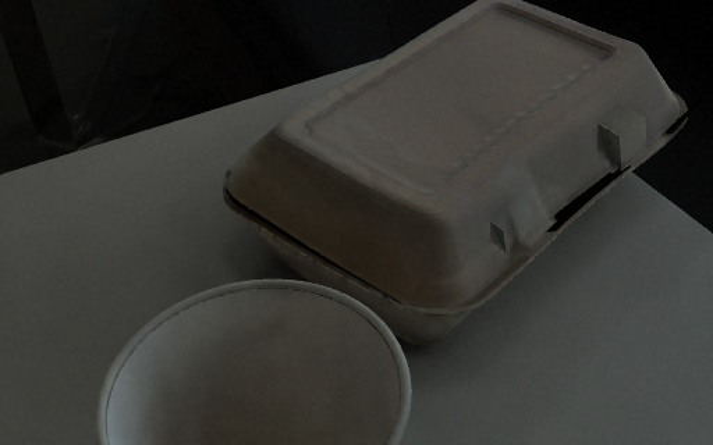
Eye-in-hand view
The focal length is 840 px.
What's the range from the camera to the takeout container seen at (450, 223), in centimeters? Leave out the unit.
35.3
Can you measure point (539, 113) to the takeout container seen at (450, 223), in centimeters? Leave out the unit.
8.7
In this photo, does point (112, 220) lie less than 120 centimetres from the point the shot was taken from?
Yes
Camera distance of point (692, 181), in centimeters? Leave out the unit.
89.5
Answer this for the image: point (435, 209) closer to the camera than point (616, 60)?
Yes
Checking: how far is point (593, 280) from point (616, 60), in centimeters? Leave out the unit.
11.6
So how far is point (112, 220) from point (692, 181), in centimeters? Leave out the unit.
65.1
Quick one: depth of point (593, 280), in centimeters? Leave out the unit.
42.8
